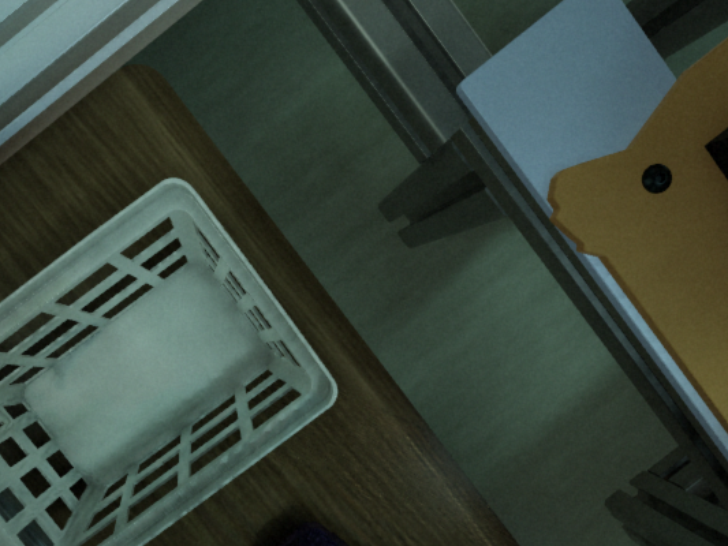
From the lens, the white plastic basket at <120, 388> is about 26 centimeters away.
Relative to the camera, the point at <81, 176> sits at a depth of 26 centimeters.
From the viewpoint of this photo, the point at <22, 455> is 25 centimeters away.
